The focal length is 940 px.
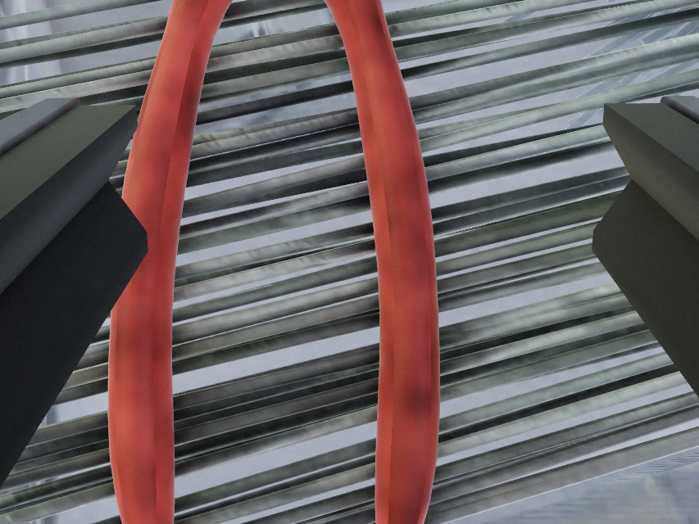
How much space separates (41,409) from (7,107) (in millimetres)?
126

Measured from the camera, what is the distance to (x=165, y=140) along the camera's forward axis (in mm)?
179

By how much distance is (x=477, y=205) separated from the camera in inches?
7.68

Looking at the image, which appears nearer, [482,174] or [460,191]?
[482,174]

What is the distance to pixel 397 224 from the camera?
0.582 feet

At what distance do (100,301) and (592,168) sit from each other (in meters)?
0.287

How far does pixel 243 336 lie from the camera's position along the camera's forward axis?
0.624 feet

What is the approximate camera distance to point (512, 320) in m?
0.193

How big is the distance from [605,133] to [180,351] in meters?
0.099

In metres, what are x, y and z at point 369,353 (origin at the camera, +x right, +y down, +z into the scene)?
(0.004, 0.019, 0.191)

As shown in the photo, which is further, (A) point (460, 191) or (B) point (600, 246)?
(A) point (460, 191)

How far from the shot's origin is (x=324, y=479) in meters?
0.185

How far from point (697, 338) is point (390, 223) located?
0.092 meters

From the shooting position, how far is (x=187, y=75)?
0.182m

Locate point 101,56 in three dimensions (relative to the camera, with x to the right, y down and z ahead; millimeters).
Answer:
(-96, -79, 363)

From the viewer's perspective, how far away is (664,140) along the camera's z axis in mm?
101

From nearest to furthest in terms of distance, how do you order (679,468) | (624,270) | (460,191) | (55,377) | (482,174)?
1. (55,377)
2. (624,270)
3. (482,174)
4. (679,468)
5. (460,191)
